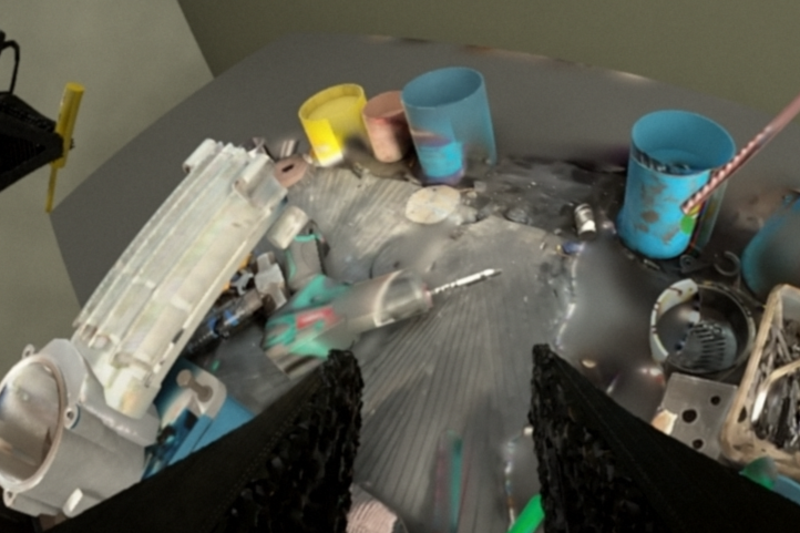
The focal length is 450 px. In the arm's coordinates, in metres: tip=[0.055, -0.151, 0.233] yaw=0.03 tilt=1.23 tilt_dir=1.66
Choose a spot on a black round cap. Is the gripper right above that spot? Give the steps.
Black round cap: pixel (707, 311)
Going straight down, the gripper lands at: (518, 516)
Offset right in the picture: about 0.201 m
Offset up in the picture: about 0.154 m
Picture right, in the arm's axes = (cos(yaw), sin(yaw)) = (cos(0.03), sin(0.03)) = (1.000, 0.030)
Picture up, in the arm's axes = (-sin(yaw), cos(yaw)) = (-0.030, 1.000)
Move = offset right * picture right + offset up * picture up = 0.201 * (1.000, 0.030) + 0.154 * (-0.030, 1.000) = (0.196, 0.160) m
Goal = tip + move = (0.055, -0.151) + (0.196, 0.160) = (0.251, 0.009) m
Distance to move = sqrt(0.196^2 + 0.160^2) = 0.253 m
Lined up (within 0.02 m)? 0.253 >= 0.02, so no
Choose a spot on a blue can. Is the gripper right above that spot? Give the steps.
Blue can: pixel (451, 110)
Going straight down, the gripper lands at: (518, 516)
Offset right in the picture: about -0.024 m
Offset up in the picture: about 0.400 m
Picture right, in the arm's axes = (cos(yaw), sin(yaw)) = (cos(0.03), sin(0.03)) = (1.000, 0.030)
Picture up, in the arm's axes = (-sin(yaw), cos(yaw)) = (-0.030, 1.000)
Move = offset right * picture right + offset up * picture up = -0.024 * (1.000, 0.030) + 0.400 * (-0.030, 1.000) = (-0.036, 0.399) m
Goal = tip + move = (0.055, -0.151) + (-0.036, 0.399) = (0.019, 0.248) m
Distance to move = sqrt((-0.036)^2 + 0.399^2) = 0.401 m
Lined up (within 0.02 m)? 0.401 >= 0.02, so no
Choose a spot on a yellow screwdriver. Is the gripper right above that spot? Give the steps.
Yellow screwdriver: pixel (67, 121)
Going straight down, the gripper lands at: (518, 516)
Offset right in the picture: about -0.279 m
Offset up in the picture: about 0.182 m
Picture right, in the arm's axes = (cos(yaw), sin(yaw)) = (cos(0.03), sin(0.03)) = (1.000, 0.030)
Picture up, in the arm's axes = (-sin(yaw), cos(yaw)) = (-0.030, 1.000)
Move = offset right * picture right + offset up * picture up = -0.279 * (1.000, 0.030) + 0.182 * (-0.030, 1.000) = (-0.284, 0.174) m
Goal = tip + move = (0.055, -0.151) + (-0.284, 0.174) = (-0.229, 0.023) m
Distance to move = sqrt((-0.284)^2 + 0.174^2) = 0.333 m
Lined up (within 0.02 m)? 0.333 >= 0.02, so no
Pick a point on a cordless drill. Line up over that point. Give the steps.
Cordless drill: pixel (298, 339)
Going straight down, the gripper lands at: (518, 516)
Offset right in the picture: about -0.193 m
Offset up in the picture: about 0.164 m
Picture right, in the arm's axes = (cos(yaw), sin(yaw)) = (cos(0.03), sin(0.03)) = (1.000, 0.030)
Picture up, in the arm's axes = (-sin(yaw), cos(yaw)) = (-0.030, 1.000)
Move = offset right * picture right + offset up * picture up = -0.193 * (1.000, 0.030) + 0.164 * (-0.030, 1.000) = (-0.198, 0.158) m
Goal = tip + move = (0.055, -0.151) + (-0.198, 0.158) = (-0.143, 0.007) m
Distance to move = sqrt((-0.198)^2 + 0.158^2) = 0.253 m
Lined up before moving (within 0.02 m)? 0.253 >= 0.02, so no
